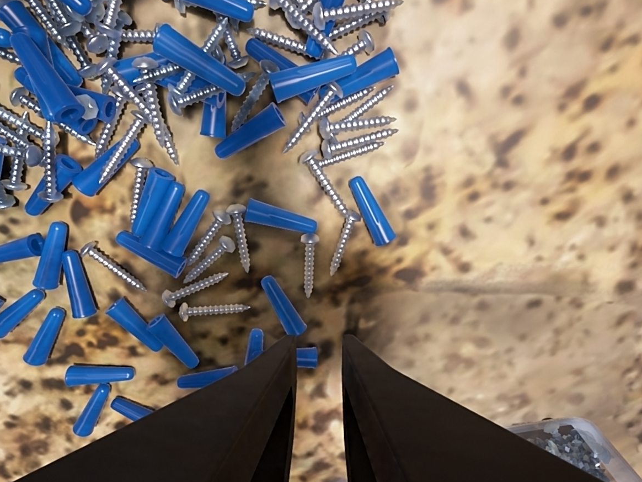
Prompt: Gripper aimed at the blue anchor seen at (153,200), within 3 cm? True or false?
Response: false

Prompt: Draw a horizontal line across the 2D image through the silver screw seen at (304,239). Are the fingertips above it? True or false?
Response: false

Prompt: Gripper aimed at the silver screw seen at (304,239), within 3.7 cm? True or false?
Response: true

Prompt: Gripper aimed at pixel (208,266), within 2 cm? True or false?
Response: false

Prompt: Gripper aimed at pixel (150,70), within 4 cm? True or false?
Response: false

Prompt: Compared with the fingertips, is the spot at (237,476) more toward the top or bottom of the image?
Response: bottom

